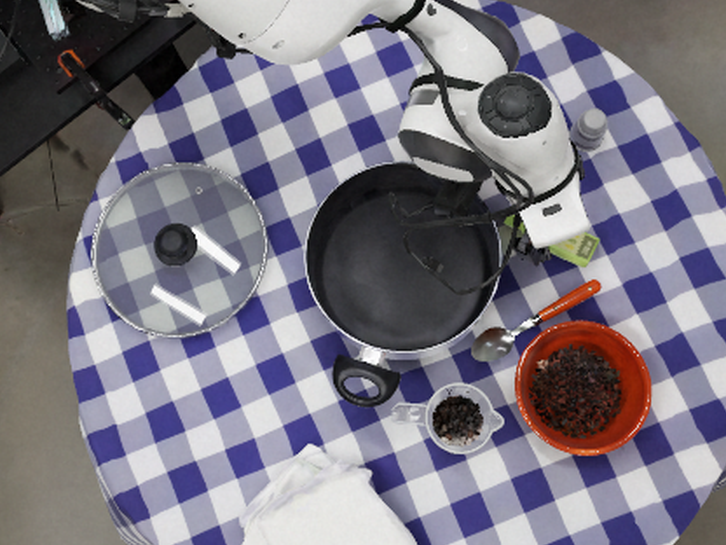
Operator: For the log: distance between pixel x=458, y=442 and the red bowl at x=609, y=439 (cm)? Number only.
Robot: 19
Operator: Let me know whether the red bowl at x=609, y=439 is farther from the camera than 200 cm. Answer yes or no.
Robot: No.
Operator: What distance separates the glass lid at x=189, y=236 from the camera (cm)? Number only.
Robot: 133
